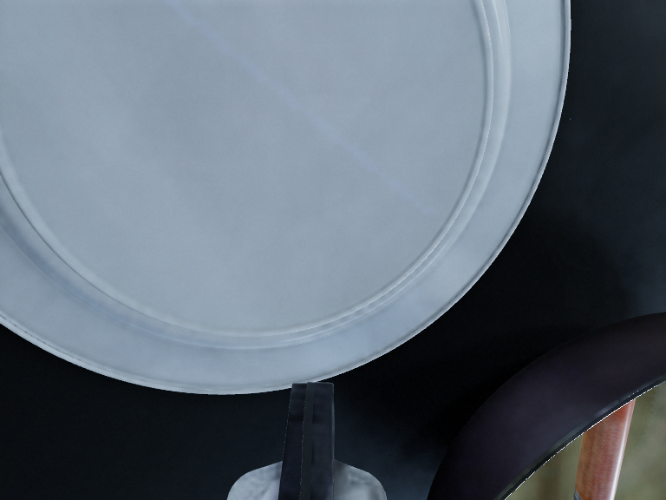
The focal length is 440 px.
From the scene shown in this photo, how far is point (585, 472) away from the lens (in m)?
0.195

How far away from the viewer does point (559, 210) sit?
163 millimetres

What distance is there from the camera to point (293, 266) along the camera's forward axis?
0.425 ft

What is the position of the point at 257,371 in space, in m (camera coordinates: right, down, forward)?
(-0.027, 0.043, 0.153)

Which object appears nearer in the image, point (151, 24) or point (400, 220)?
point (151, 24)

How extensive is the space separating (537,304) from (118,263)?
157mm

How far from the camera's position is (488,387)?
196 millimetres

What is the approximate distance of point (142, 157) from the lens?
10.7 cm

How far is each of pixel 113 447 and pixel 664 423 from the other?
10.05 inches

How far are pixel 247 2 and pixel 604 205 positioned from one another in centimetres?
14.7

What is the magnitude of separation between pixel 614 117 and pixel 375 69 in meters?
0.096

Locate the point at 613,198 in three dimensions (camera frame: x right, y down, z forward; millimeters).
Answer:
(108, -20, 167)

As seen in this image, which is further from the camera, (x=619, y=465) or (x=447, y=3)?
(x=619, y=465)

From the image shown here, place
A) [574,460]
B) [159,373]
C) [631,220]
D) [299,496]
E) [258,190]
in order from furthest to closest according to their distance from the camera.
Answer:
[574,460] > [631,220] > [159,373] > [258,190] > [299,496]

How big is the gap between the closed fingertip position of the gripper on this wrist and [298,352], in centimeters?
2.6

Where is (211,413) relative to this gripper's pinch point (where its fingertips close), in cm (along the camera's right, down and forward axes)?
(-4.0, 1.5, 3.4)

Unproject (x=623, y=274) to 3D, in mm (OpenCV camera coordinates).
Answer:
(125, 11, 186)

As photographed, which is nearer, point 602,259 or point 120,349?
point 120,349

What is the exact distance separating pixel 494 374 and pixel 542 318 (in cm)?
3.2

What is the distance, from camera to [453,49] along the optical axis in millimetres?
114

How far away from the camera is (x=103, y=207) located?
0.109 m

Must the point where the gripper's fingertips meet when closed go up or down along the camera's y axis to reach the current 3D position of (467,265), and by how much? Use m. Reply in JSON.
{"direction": "up", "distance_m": 0.040}

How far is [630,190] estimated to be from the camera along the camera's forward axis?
16.7 centimetres

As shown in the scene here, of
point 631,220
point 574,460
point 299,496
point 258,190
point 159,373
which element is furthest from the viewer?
point 574,460

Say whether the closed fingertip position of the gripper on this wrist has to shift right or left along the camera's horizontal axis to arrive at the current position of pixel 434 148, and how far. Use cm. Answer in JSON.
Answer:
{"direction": "right", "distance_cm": 3.5}

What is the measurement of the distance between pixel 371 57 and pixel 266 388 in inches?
4.56

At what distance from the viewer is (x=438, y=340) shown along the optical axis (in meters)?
0.176
